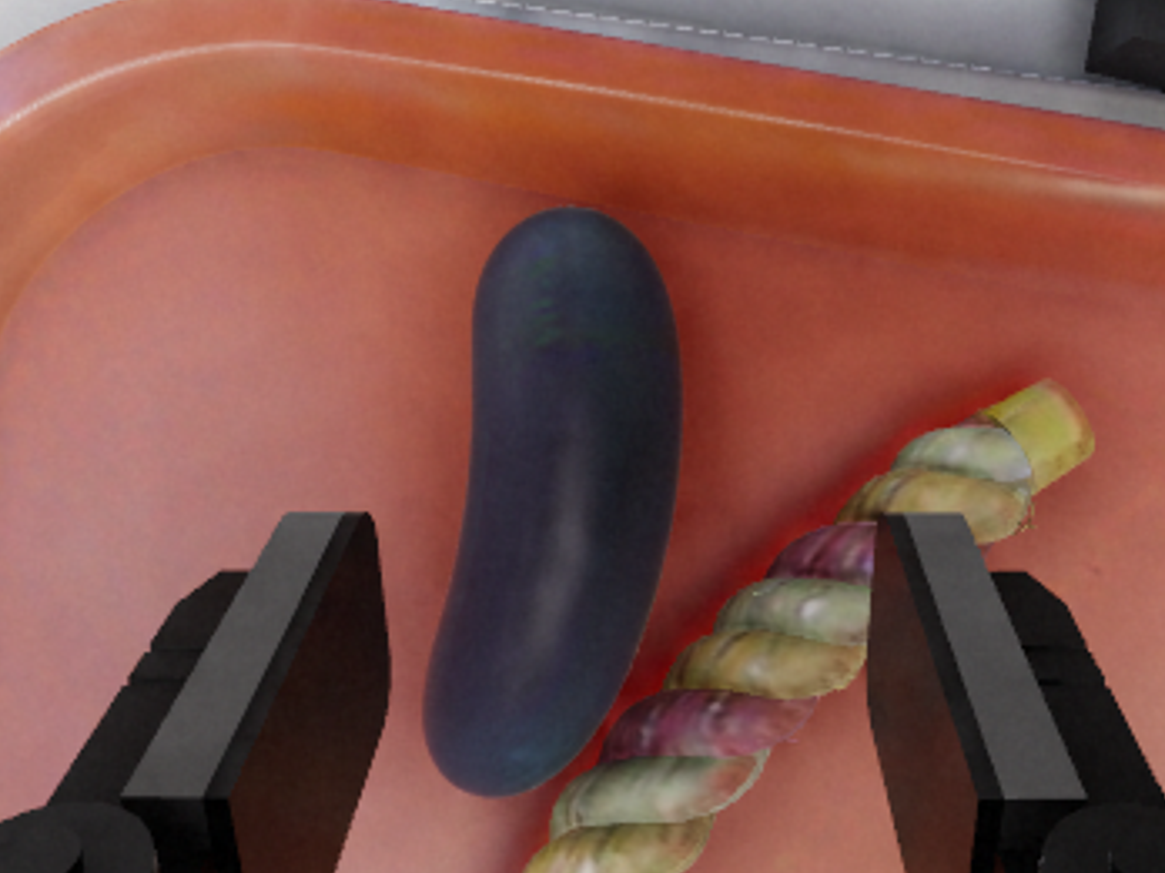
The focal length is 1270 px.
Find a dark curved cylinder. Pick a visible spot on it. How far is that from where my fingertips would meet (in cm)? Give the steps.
Where the fingertips would meet: at (625, 632), depth ≈ 11.1 cm
Dark curved cylinder: at (544, 690), depth ≈ 14.4 cm
Forward = object depth - fingertip depth = 14.4 - 11.1 = 3.3 cm
Right of the fingertips ≈ -1.1 cm
Down from the fingertips ≈ 1.4 cm
Distance = sqrt(forward^2 + right^2 + down^2) = sqrt(3.3^2 + (-1.1)^2 + 1.4^2) = 3.7 cm
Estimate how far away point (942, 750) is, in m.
0.087
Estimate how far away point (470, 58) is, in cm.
15.8
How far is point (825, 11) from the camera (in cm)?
19.1
